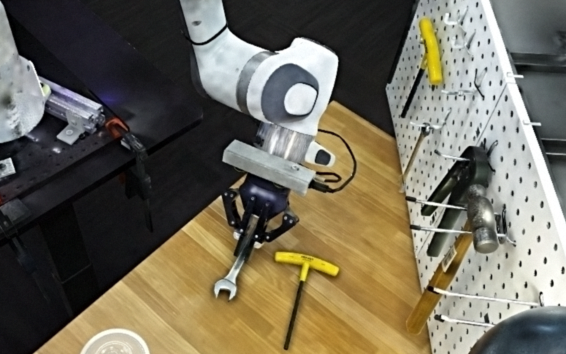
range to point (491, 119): 78 centimetres
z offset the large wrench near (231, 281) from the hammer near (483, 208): 30 centimetres
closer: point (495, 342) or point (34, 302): Point (495, 342)
